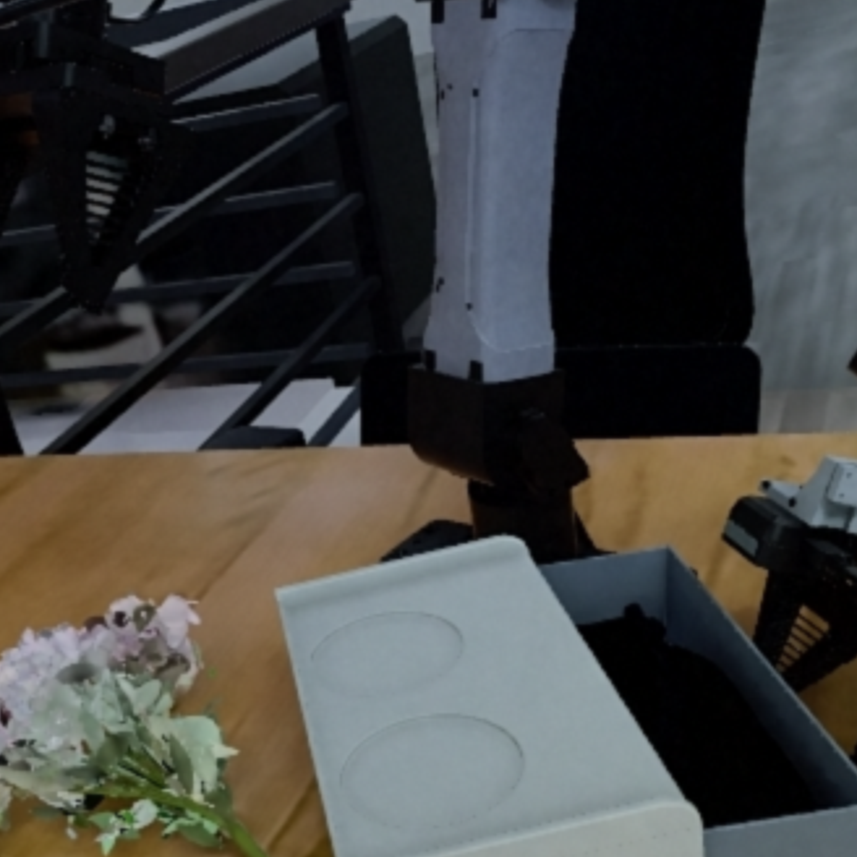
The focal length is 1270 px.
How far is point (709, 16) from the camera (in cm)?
138.6
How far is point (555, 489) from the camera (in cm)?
73.9
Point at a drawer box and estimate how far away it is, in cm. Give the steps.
Position in the image: (398, 667)
Edges: (324, 809), (800, 700)
Span in the image = sqrt((800 - 324)^2 + (809 - 700)^2) = 488 px
Physical span: about 22.2 cm
Distance = focal length * physical span / span in the image = 1270 * 22.2 / 488 = 57.8 cm
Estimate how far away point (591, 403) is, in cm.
148.2
